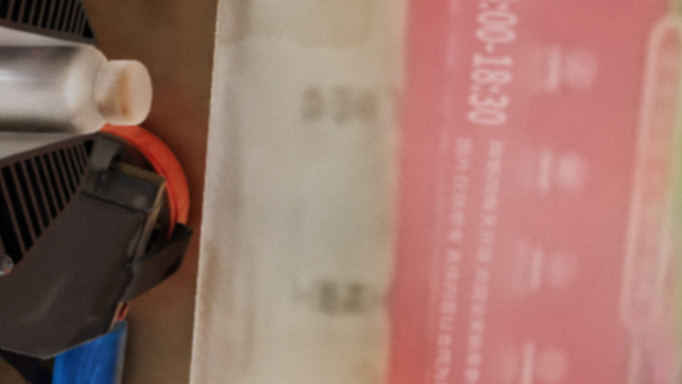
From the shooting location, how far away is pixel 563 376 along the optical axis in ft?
0.792

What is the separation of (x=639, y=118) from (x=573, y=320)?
6.5 cm

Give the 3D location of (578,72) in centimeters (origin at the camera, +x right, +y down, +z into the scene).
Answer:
(6.9, -3.5, 21.8)

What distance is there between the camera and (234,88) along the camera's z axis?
0.714 feet

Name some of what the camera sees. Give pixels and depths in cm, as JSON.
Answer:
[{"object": "white vial", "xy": [109, 94], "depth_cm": 16.9}]

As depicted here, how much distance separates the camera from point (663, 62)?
0.217m

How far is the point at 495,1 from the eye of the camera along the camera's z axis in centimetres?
21.3

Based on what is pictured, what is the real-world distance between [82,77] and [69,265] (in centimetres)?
14.8

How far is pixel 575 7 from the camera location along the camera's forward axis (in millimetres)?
213

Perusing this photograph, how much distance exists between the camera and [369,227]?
0.750ft

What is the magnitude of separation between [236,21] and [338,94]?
3.6 centimetres

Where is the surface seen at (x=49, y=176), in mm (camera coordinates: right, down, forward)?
(-62, -4, 163)

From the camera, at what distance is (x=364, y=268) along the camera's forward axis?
0.232 metres

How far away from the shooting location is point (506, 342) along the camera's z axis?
0.238 metres

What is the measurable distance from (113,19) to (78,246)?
0.406 ft
